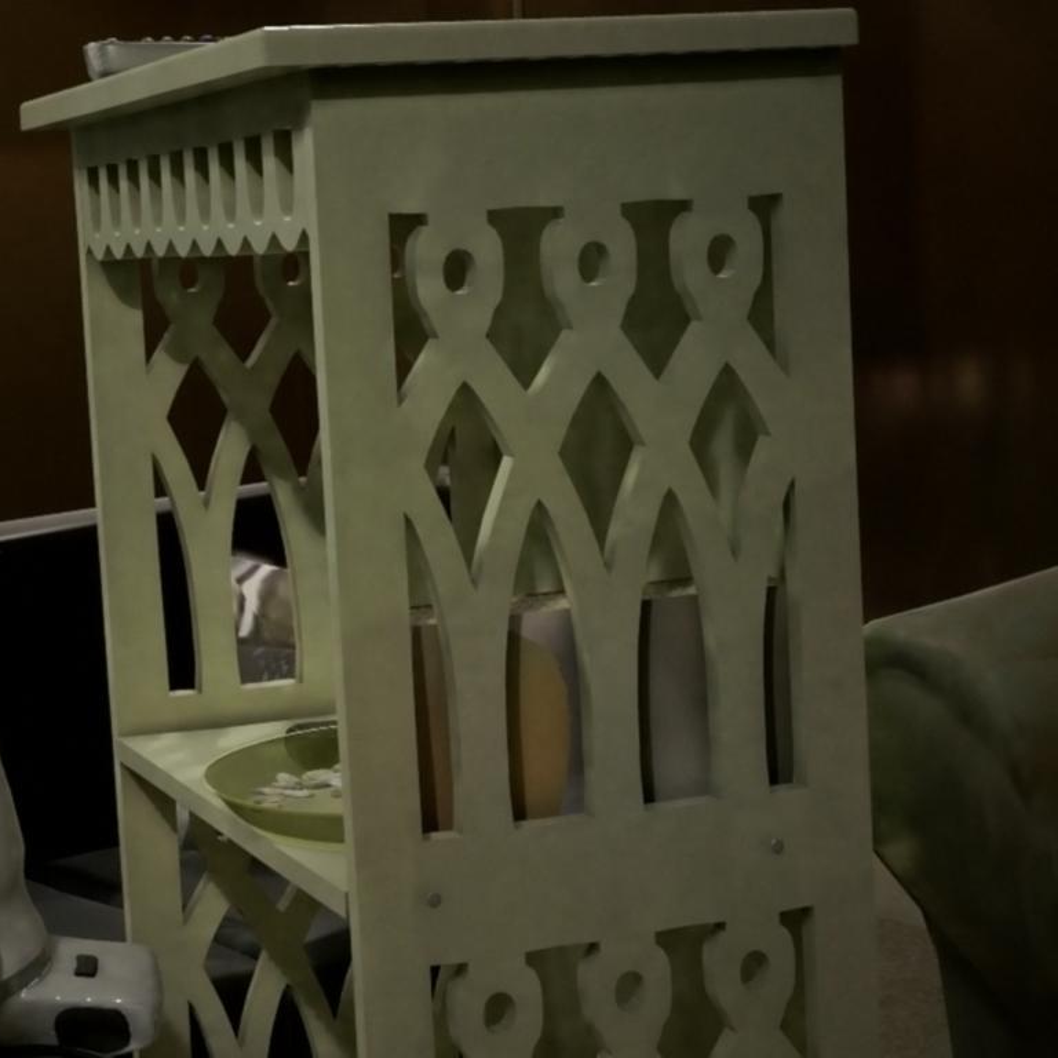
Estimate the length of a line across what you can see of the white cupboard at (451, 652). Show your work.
Actual span ≈ 40.7 cm
Endpoints: (438, 22), (460, 1050)
Span in the image = sqrt((460 - 438)^2 + (1050 - 22)^2) = 1028 px
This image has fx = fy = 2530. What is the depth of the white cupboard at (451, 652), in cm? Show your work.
Depth = focal length * actual span / span in the image = 2530 * 40.7 / 1028 = 100.2 cm
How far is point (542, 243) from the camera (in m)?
1.013
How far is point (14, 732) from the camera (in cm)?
276.2
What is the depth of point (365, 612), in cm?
99.0
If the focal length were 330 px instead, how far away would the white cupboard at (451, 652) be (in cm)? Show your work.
Depth = focal length * actual span / span in the image = 330 * 40.7 / 1028 = 13.1 cm
